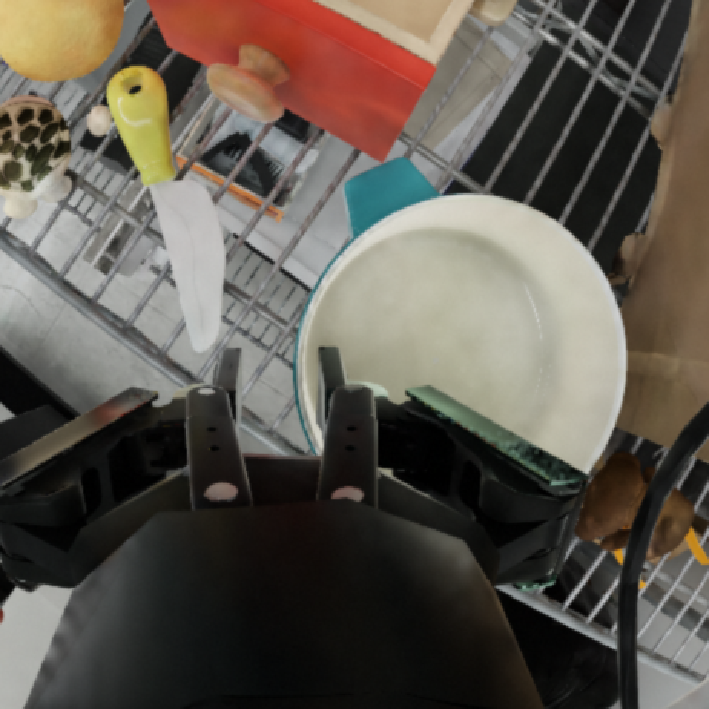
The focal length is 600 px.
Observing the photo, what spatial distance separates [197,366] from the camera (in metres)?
0.97

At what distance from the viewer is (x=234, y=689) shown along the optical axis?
0.162ft

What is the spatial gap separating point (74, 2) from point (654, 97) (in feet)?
0.99

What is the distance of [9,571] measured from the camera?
0.383ft

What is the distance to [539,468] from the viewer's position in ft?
0.42

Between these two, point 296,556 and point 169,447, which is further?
point 169,447

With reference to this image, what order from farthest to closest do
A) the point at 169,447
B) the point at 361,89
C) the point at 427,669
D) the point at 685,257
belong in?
the point at 685,257, the point at 361,89, the point at 169,447, the point at 427,669

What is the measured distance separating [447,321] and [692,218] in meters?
0.13

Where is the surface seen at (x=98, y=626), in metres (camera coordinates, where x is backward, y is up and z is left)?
(-0.063, -0.034, 0.029)

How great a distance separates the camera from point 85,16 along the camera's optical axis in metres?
0.19

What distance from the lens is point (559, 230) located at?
21.0 cm

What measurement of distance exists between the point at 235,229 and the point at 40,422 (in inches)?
16.37

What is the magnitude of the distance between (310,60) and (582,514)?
0.23m

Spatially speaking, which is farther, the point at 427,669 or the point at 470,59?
the point at 470,59

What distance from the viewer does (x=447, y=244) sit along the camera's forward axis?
0.26 meters

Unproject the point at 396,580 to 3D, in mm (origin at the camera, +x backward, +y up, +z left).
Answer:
(-69, -27, -6)

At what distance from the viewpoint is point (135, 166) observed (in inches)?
9.74
